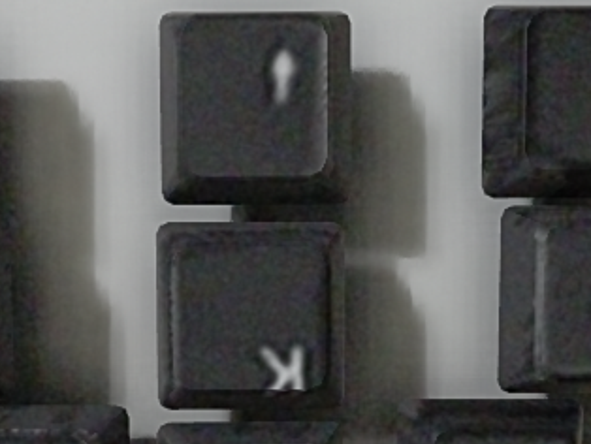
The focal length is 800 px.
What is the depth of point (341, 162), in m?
0.07
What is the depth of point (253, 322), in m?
0.07
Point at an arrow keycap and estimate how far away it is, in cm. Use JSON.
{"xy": [285, 126], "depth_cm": 7.1}
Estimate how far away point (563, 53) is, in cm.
7.1
